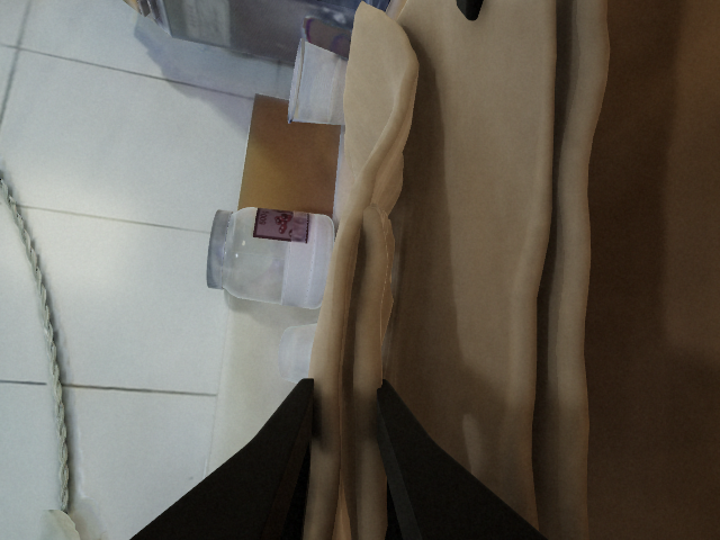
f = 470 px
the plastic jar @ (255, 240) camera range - 62.3 cm
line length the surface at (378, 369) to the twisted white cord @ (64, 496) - 72.1 cm
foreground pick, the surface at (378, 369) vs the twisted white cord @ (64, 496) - the surface at (378, 369)
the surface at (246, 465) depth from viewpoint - 7.0 cm
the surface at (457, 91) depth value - 16.2 cm
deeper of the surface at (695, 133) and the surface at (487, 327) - the surface at (695, 133)
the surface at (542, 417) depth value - 10.3 cm
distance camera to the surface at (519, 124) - 11.4 cm
